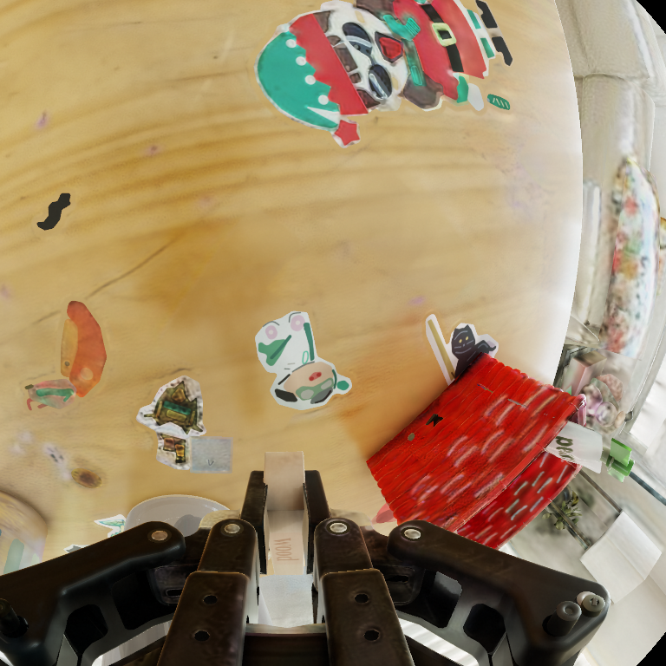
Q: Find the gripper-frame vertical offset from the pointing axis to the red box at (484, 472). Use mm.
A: Down by 16 mm.
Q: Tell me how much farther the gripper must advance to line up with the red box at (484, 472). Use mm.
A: About 30 mm.
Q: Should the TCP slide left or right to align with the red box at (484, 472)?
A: Right.
